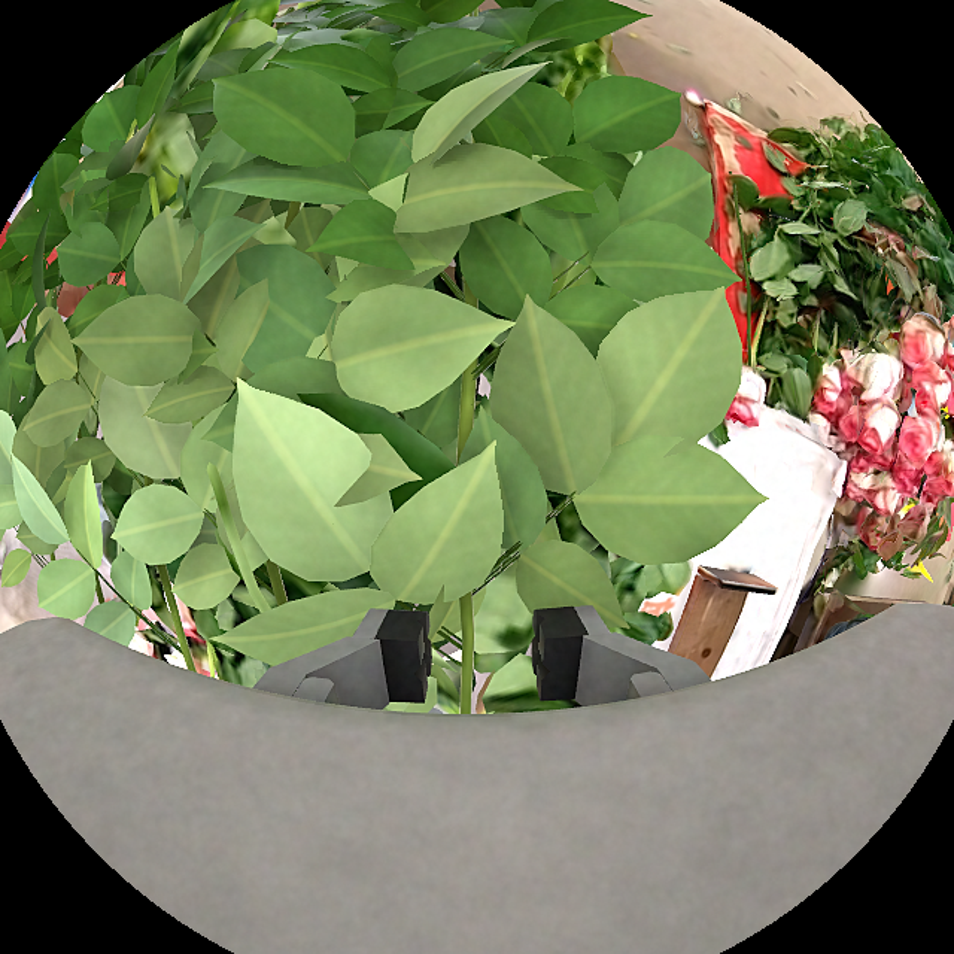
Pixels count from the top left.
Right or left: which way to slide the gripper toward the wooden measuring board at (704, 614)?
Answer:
right
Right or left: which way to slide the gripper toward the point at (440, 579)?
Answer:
left
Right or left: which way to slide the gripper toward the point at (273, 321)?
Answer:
left
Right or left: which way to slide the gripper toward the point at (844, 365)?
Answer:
right
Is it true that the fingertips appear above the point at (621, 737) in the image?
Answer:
yes
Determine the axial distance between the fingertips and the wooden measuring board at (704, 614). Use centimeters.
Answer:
21 cm
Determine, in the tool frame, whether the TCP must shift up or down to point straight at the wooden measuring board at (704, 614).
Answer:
down
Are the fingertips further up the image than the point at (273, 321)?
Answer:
no
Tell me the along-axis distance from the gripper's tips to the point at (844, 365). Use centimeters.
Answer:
16 cm
